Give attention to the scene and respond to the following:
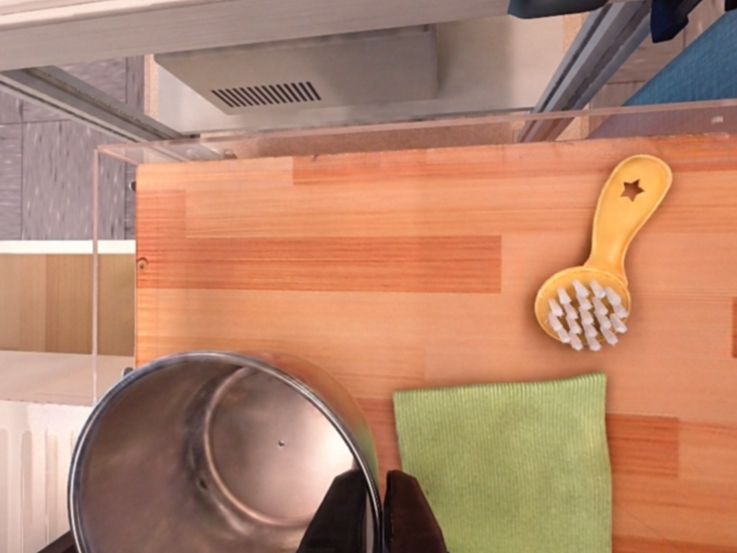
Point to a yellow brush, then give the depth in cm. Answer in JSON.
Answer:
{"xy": [604, 308], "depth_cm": 12.8}

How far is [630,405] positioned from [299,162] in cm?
21.5

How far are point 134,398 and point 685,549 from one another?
25.9 cm

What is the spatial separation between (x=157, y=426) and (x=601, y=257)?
216mm

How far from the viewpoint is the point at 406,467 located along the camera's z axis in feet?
0.56

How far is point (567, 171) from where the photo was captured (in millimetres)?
156

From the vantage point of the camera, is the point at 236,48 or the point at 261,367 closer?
the point at 261,367

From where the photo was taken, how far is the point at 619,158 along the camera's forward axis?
151 mm

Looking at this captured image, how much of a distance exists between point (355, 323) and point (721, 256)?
0.18 m

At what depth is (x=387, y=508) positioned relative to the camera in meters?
0.10

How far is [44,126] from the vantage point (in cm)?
88.9

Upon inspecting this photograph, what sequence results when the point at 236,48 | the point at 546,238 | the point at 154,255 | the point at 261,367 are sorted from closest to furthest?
the point at 261,367
the point at 546,238
the point at 154,255
the point at 236,48

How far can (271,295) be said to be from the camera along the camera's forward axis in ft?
0.63

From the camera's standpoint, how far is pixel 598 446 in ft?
0.49

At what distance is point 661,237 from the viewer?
147 millimetres

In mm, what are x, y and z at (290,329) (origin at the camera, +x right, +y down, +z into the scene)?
(-43, 30, 191)

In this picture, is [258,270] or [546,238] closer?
[546,238]

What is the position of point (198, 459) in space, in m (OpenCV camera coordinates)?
(-0.083, 0.090, 0.169)
